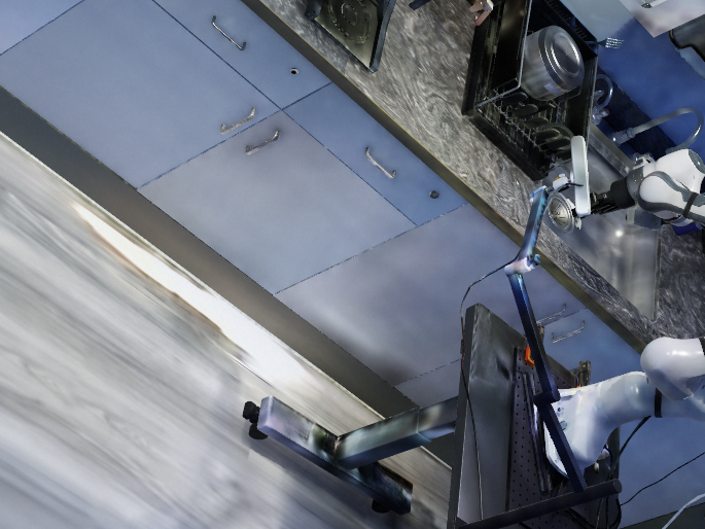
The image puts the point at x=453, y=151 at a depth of 4.1 meters.
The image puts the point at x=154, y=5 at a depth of 3.8 meters.
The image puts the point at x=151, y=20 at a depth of 3.9 meters.
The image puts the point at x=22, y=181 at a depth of 4.2 meters.
